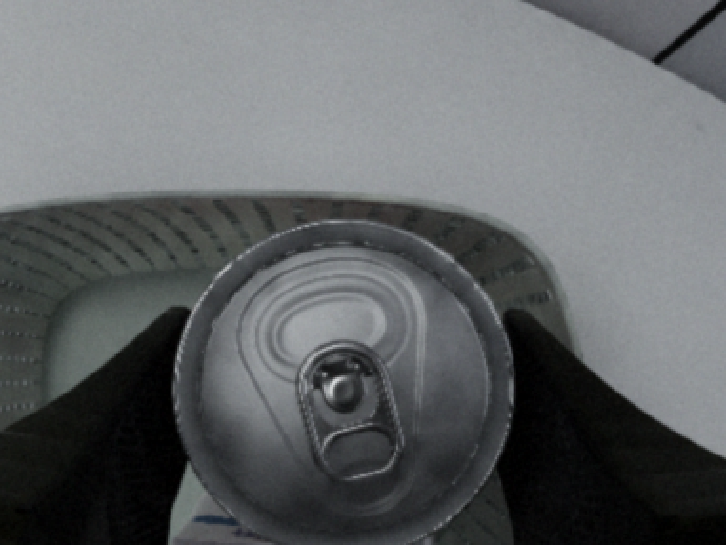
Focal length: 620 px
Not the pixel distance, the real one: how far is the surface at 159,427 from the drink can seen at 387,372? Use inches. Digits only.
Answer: 1.5
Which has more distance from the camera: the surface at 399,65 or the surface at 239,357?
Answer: surface at 399,65
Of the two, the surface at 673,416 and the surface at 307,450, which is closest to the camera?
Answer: surface at 307,450
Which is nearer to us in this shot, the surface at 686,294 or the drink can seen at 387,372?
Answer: drink can seen at 387,372
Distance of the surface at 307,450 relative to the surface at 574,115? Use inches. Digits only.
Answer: 8.8
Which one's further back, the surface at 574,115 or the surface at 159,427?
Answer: surface at 574,115
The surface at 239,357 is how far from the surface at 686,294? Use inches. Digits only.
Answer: 9.2
